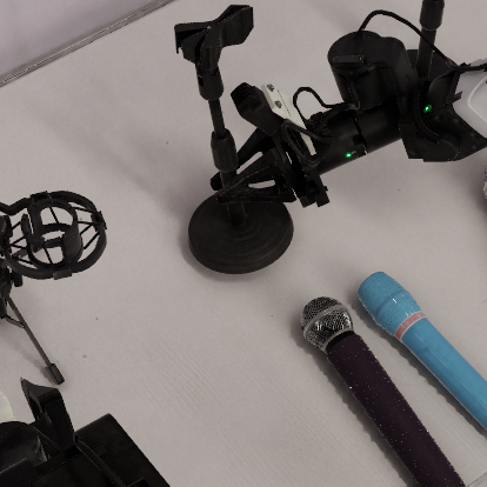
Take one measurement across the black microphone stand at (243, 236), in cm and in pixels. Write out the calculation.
Physical span ≈ 10.8 cm
Endpoints: (188, 230), (290, 242)
Span in pixels = √((290 − 188)² + (242 − 230)²) = 103 px
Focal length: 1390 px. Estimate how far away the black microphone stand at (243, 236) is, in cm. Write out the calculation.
Depth = focal length × physical span / span in pixels = 1390 × 10.8 / 103 = 145.7 cm
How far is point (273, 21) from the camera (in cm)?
169.6
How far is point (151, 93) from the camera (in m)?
1.627
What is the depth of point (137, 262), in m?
1.476
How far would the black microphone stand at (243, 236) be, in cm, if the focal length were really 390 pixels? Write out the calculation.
Depth = focal length × physical span / span in pixels = 390 × 10.8 / 103 = 40.9 cm
